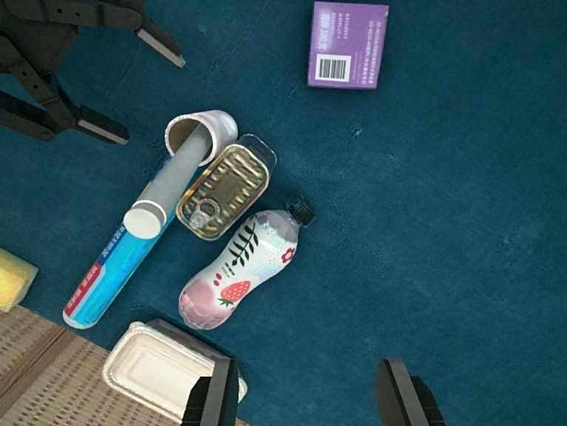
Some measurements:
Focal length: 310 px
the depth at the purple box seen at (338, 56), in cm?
Roughly 29.7cm from the viewpoint.
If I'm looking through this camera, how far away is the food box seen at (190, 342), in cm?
43.8cm from the camera.
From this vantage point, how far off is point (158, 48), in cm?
Maybe 22.1cm.
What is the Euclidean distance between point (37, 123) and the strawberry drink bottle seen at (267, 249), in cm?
Close to 21.9cm.
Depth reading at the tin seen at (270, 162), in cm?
Looks like 31.0cm.
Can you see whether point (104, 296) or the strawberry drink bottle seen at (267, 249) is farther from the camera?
That's point (104, 296).
